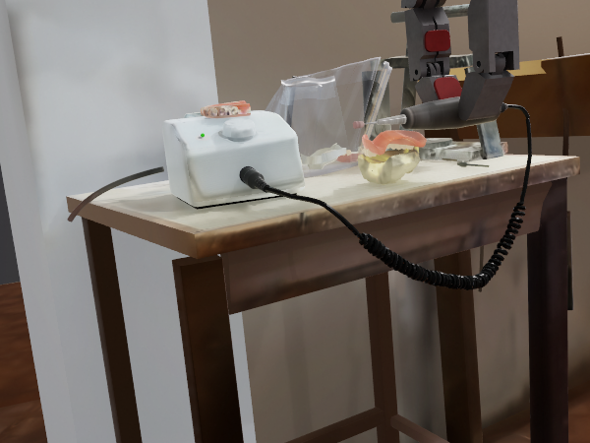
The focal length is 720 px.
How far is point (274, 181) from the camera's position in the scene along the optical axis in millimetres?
694

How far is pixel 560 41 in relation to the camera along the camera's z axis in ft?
3.537

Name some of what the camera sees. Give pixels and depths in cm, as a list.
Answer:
- cream plaster dental cast (398, 162): 70.5 cm
- pink denture (233, 109): 71.7 cm
- grey rotary handpiece (432, 120): 68.6 cm
- black coiled cord (463, 282): 67.1 cm

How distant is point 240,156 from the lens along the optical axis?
26.97 inches

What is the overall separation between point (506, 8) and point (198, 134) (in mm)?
306

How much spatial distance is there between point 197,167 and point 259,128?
0.079 meters

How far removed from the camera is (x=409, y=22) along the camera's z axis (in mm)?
740

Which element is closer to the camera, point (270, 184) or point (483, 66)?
point (483, 66)

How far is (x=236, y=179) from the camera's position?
0.682 m

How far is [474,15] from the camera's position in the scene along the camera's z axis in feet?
2.134

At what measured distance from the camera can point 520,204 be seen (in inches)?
28.99

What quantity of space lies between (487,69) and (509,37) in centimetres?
3.6

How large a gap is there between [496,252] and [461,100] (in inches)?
6.14

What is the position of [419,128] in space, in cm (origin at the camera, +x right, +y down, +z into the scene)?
(11.9, -8.9, 68.9)

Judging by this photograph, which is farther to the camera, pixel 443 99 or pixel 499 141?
pixel 499 141

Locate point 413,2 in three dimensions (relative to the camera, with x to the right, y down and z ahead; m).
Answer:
(0.120, -0.222, 0.729)

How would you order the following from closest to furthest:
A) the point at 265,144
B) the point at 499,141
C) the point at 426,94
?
the point at 265,144, the point at 426,94, the point at 499,141

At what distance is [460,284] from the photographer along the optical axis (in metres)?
0.666
